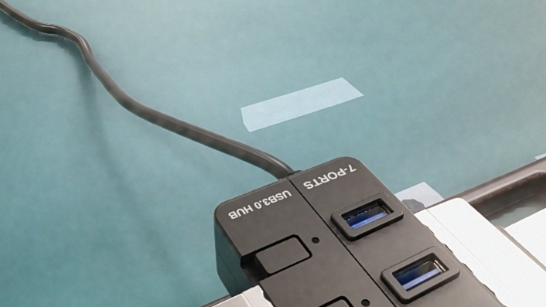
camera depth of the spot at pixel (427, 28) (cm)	35.5
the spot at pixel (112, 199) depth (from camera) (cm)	23.8
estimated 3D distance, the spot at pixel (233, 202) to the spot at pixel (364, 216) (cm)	3.4
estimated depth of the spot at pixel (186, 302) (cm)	20.3
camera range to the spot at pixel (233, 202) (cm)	15.9
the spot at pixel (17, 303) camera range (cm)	20.0
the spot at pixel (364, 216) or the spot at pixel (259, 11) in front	spot at pixel (364, 216)
